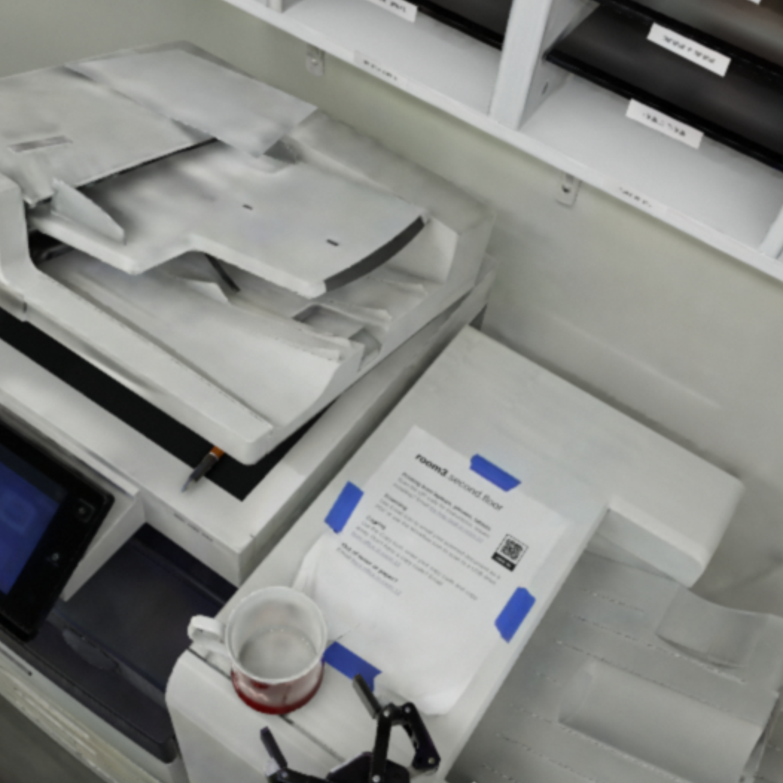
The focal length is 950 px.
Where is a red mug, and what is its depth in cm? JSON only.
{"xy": [274, 627], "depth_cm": 94.6}
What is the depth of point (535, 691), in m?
1.034
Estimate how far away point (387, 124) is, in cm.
134.9
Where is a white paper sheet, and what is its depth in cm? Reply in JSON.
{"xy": [445, 633], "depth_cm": 97.4}
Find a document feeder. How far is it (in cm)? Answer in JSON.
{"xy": [48, 161], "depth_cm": 96.3}
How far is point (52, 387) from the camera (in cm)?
107.8
